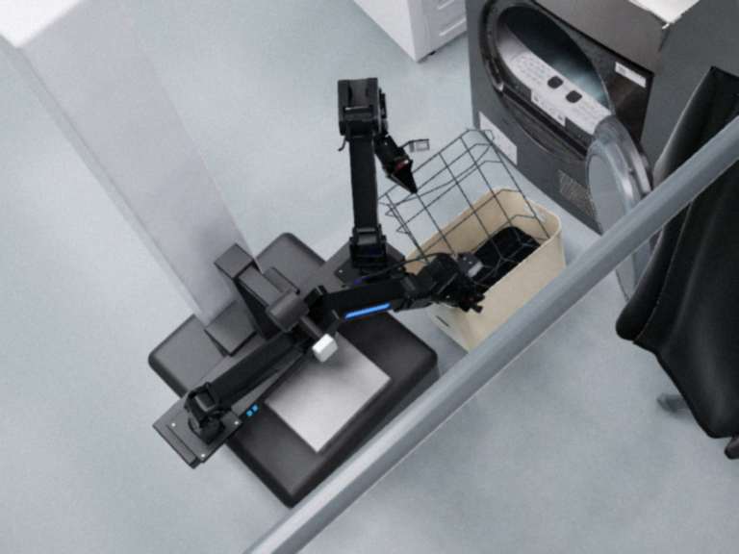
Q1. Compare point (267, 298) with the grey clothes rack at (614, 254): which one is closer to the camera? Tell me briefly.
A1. the grey clothes rack at (614, 254)

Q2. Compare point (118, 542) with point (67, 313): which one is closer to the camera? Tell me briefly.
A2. point (118, 542)

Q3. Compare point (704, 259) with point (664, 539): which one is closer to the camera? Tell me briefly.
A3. point (704, 259)

